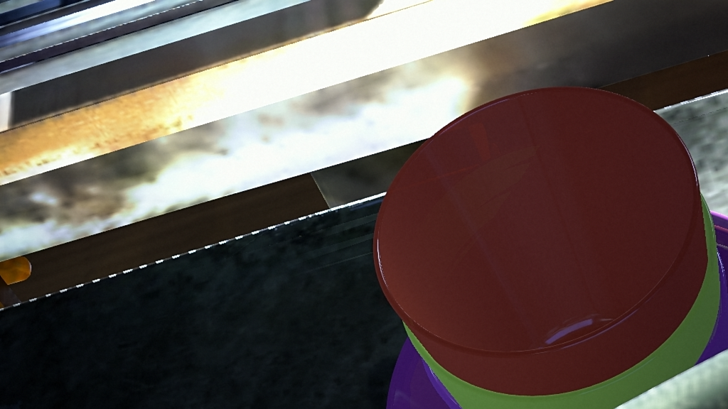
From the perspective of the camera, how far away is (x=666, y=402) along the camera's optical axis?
0.452 ft

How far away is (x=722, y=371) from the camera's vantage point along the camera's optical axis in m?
0.138

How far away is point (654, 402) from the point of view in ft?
0.457

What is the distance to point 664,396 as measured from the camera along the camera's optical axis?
139 mm

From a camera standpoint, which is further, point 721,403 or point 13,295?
point 13,295

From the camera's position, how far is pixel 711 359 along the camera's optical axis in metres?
0.143

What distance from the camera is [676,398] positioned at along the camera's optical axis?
0.450 feet

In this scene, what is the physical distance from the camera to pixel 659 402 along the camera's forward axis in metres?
0.139

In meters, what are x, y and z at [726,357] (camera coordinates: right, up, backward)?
(0.028, -0.012, -0.141)

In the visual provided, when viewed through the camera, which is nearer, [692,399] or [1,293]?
[692,399]

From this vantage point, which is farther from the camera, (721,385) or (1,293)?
(1,293)

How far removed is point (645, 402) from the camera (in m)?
0.141

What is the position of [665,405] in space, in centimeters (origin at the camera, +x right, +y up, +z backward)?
(2.3, -1.5, -13.7)

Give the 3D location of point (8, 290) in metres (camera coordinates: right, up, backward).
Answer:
(-0.177, -0.043, -0.906)

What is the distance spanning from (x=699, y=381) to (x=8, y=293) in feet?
2.604

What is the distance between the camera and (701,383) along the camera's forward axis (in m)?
0.138
